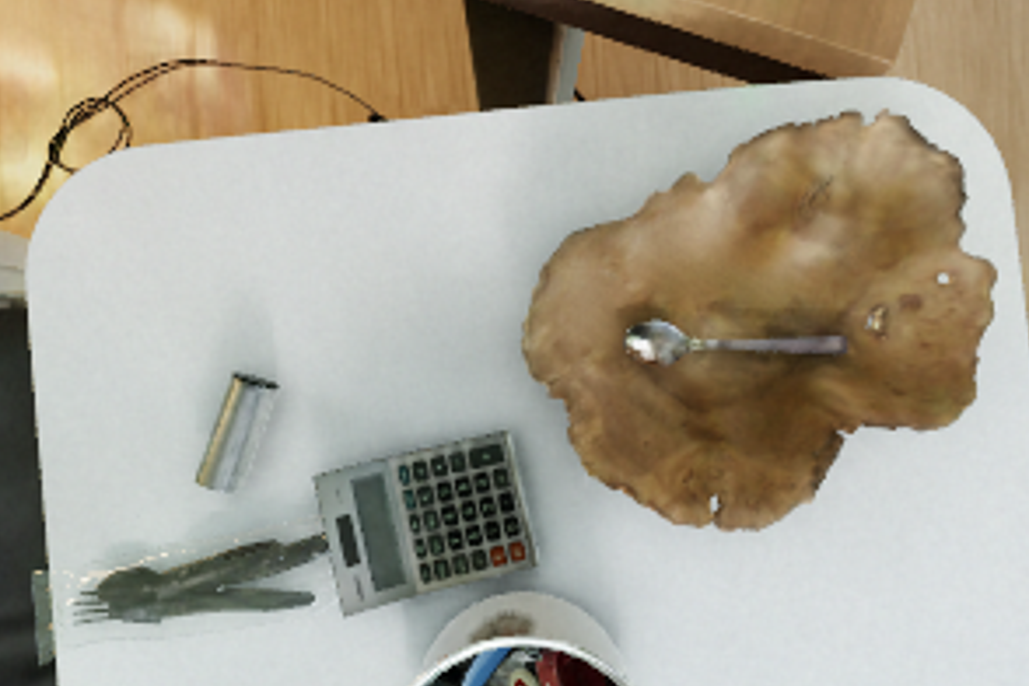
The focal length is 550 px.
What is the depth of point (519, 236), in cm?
42.2
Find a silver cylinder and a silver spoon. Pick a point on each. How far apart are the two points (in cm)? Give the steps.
Silver cylinder: pixel (239, 400), depth ≈ 38.7 cm
Silver spoon: pixel (663, 337), depth ≈ 40.6 cm
Gap across the image ≈ 30.4 cm
Depth gap = 40.6 − 38.7 = 1.9 cm
Total distance = √(gap across the image² + depth gap²) = √(30.4² + 1.9²) = 30.5 cm
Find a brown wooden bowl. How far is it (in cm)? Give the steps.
Pixel: (883, 239)
Opposite edges: (567, 434), (965, 223)
Size in pixels = √((965 − 567)² + (434 − 223)²) = 450 px
Actual size ≈ 29.4 cm
Distance = focal length × actual size ÷ size in pixels = 550 × 29.4 ÷ 450 = 35.9 cm
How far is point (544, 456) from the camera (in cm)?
41.9
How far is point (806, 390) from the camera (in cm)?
39.3
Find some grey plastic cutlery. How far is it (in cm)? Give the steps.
Pixel: (169, 579)
Opposite edges: (35, 621), (332, 562)
Size in pixels = √((332 − 35)² + (621 − 562)²) = 303 px
Actual size ≈ 23.2 cm
Distance = focal length × actual size ÷ size in pixels = 550 × 23.2 ÷ 303 = 42.1 cm
